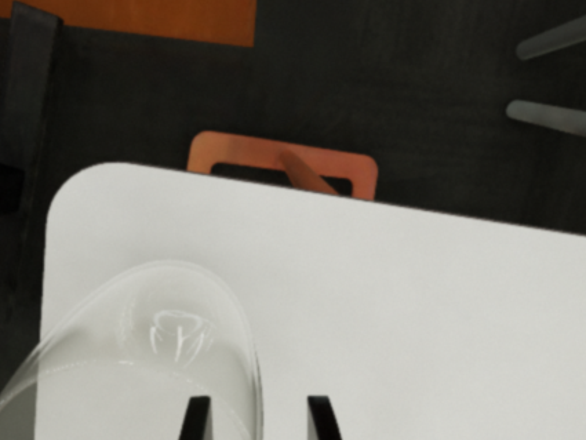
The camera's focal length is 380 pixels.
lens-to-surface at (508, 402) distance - 10.0 inches.
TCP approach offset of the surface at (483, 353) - 3.9 inches.
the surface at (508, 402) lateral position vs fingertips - 6.5 inches right.
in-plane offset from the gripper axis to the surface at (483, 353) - 5.5 inches right, 1.4 inches down.
